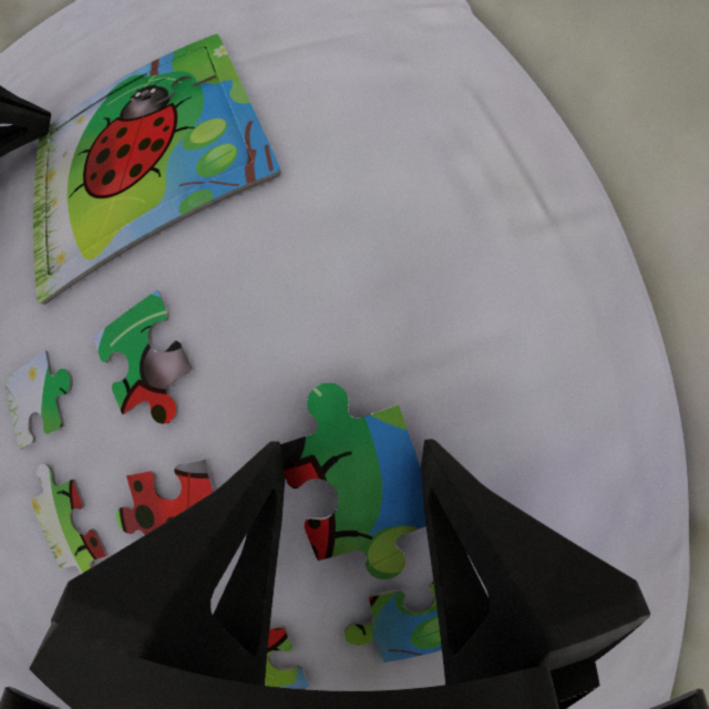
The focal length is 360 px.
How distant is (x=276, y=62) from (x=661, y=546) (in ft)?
1.203

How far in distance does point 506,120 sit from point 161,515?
10.52 inches

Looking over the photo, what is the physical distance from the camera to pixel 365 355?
0.145 m

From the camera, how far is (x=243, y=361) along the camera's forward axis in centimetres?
14.4

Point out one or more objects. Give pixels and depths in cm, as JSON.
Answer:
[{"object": "ladybug puzzle board", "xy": [186, 163], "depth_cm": 15.3}]

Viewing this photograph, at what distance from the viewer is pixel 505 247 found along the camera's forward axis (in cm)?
15.3

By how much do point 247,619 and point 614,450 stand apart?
0.560ft

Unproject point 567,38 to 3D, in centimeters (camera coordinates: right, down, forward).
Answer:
(12.3, -18.2, 12.6)

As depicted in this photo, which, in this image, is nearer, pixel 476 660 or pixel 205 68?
pixel 476 660

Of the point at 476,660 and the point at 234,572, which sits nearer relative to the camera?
the point at 476,660

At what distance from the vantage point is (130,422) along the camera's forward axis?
0.139 m

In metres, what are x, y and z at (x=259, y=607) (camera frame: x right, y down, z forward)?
(-0.025, 0.066, 0.076)

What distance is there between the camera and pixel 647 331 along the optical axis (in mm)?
150

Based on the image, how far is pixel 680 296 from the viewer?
0.134 m

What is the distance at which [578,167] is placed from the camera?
0.162 m

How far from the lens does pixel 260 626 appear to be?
7.3cm

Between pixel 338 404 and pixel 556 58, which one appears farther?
pixel 556 58

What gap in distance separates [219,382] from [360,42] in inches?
8.62
